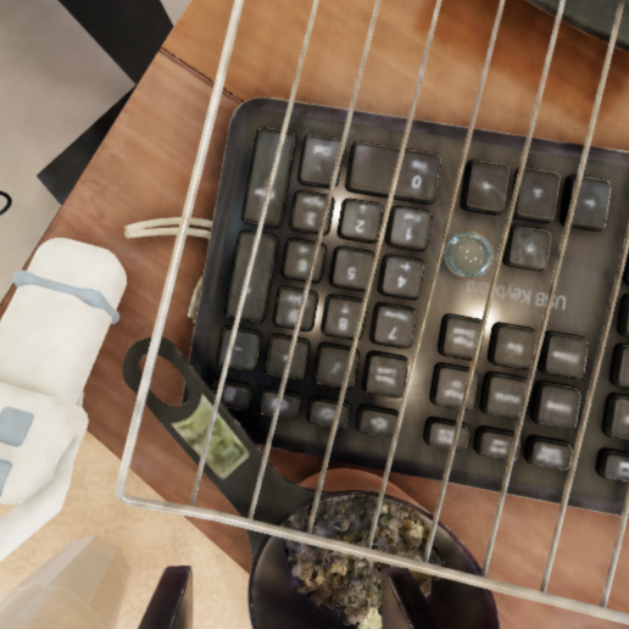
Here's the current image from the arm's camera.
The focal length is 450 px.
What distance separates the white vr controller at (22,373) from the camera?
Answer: 13.9 cm
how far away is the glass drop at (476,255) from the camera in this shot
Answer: 16.7 cm
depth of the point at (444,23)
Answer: 18.1 cm
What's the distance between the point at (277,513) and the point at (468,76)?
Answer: 18.7 cm
